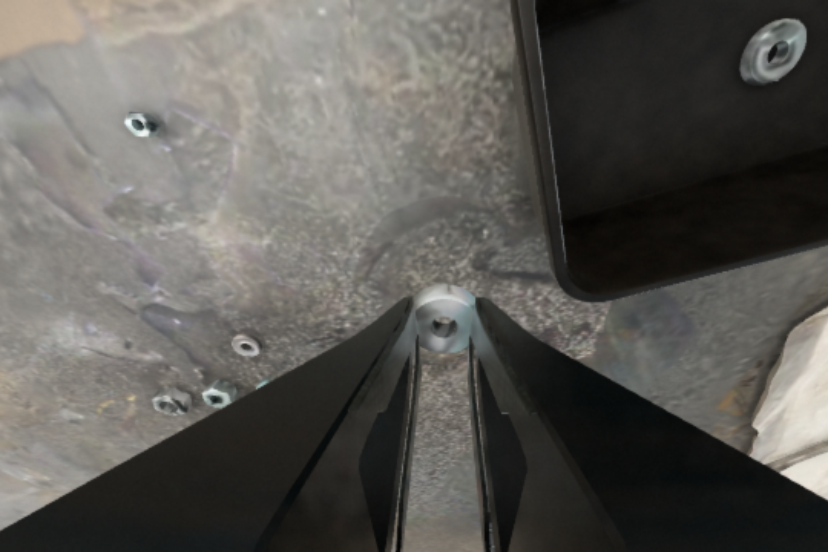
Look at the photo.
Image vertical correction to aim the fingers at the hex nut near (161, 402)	down
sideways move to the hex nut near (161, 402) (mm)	212 to the left
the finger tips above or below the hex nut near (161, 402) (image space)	above
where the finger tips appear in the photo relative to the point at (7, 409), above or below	above
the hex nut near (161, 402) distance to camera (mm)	244
